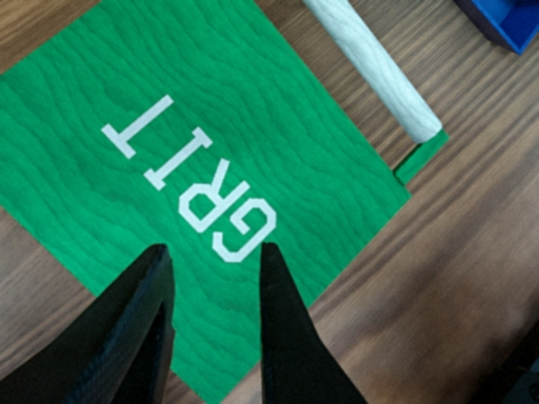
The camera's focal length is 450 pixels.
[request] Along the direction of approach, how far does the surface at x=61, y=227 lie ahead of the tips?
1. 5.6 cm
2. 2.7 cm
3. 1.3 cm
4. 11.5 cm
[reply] 1. 5.6 cm
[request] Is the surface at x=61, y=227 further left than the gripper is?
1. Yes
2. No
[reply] 1. Yes
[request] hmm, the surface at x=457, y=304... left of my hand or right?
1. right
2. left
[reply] 1. right
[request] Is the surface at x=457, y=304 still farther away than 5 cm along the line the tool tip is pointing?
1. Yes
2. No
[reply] 1. Yes
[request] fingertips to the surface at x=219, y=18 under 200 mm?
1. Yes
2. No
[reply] 1. Yes
